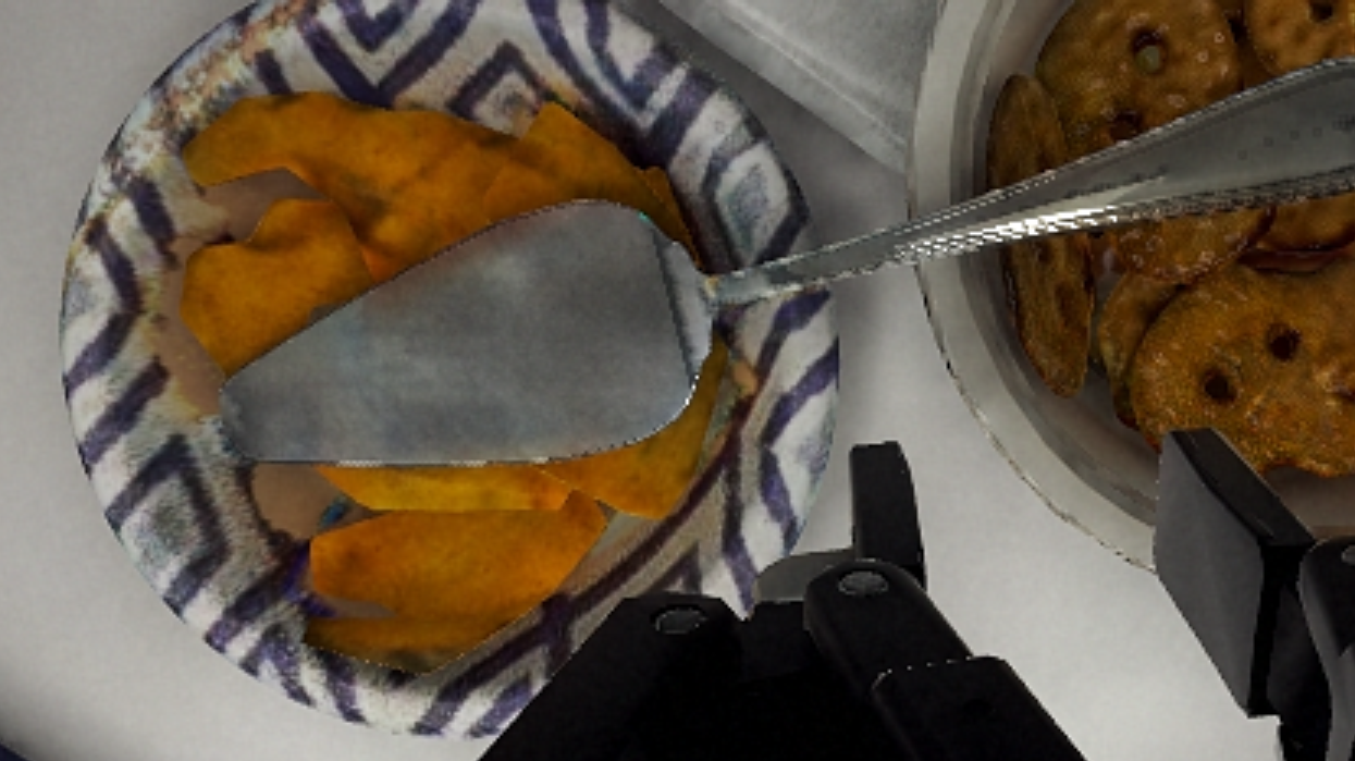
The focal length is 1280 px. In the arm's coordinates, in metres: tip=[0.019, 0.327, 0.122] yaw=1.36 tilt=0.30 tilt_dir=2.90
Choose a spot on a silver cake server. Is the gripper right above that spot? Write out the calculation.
Silver cake server: pixel (419, 380)
Spot straight below the gripper: (919, 428)
Gap right in the image ≈ -0.104 m
Gap up in the image ≈ 0.017 m
Image right, in the arm's axes = (cos(yaw), sin(yaw)) = (cos(1.36), sin(1.36)) = (0.209, 0.978)
Image up, in the arm's axes = (-sin(yaw), cos(yaw)) = (-0.978, 0.209)
Move = gap right × image right + gap up × image up = -0.104 × (0.209, 0.978) + 0.017 × (-0.978, 0.209) = (-0.038, -0.098) m
Goal = tip + move = (0.019, 0.327) + (-0.038, -0.098) = (-0.019, 0.229) m
Distance to move = √((-0.038)² + (-0.098)²) = 0.105 m
Lined up (within 0.02 m)? 0.105 ≥ 0.02, so no
